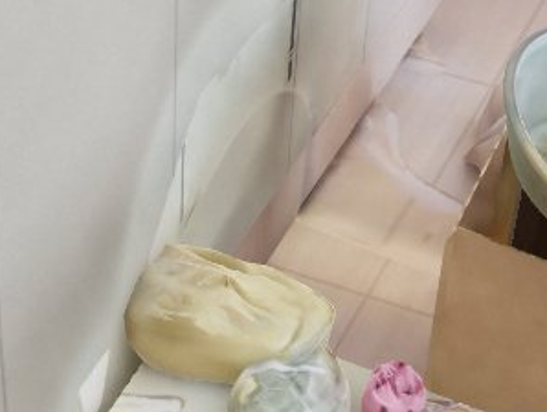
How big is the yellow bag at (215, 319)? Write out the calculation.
Real size: about 23.6 cm
Edge pixels: (131, 294), (315, 349)
Size in the image = sqrt((315 - 131)^2 + (349 - 294)^2) = 192 px
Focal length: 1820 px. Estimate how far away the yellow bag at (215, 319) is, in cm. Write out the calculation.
Distance from the camera = focal length * real size / size in the image = 1820 * 23.6 / 192 = 223.7 cm
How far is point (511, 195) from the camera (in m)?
2.539
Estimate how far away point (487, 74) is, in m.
3.151
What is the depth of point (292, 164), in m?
2.731
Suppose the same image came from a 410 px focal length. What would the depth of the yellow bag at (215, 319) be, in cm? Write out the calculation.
Distance from the camera = focal length * real size / size in the image = 410 * 23.6 / 192 = 50.4 cm
